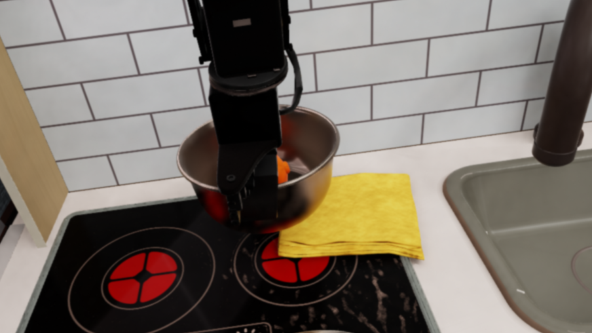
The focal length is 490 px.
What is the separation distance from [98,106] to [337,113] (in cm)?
21.7

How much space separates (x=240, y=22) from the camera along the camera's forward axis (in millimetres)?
221

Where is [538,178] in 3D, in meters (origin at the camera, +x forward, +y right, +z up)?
(0.451, 0.218, -0.010)

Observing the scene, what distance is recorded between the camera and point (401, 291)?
1.115 feet

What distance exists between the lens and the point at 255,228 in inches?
13.04

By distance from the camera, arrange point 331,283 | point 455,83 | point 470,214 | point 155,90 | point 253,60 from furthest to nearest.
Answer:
point 455,83 → point 155,90 → point 470,214 → point 331,283 → point 253,60

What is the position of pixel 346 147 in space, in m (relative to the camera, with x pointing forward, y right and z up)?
(0.488, 0.050, 0.019)

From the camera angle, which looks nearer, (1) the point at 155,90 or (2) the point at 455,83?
(1) the point at 155,90

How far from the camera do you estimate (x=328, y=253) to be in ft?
1.214

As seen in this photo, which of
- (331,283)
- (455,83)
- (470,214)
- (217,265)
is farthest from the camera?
(455,83)

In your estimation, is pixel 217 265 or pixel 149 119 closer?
pixel 217 265

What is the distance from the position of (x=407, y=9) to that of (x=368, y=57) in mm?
51

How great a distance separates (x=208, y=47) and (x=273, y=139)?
0.058m

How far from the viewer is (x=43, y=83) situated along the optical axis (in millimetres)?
414

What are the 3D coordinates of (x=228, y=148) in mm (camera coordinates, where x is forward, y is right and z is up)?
(257, -35, 9)

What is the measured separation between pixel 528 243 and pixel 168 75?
1.149 ft

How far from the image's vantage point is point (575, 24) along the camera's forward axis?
0.334m

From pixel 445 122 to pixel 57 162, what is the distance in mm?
375

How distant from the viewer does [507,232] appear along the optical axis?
1.488 feet

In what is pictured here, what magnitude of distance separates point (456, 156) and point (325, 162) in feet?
0.671

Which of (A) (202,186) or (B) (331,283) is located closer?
(A) (202,186)

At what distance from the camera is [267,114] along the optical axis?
248 mm

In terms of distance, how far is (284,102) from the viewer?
0.452 meters
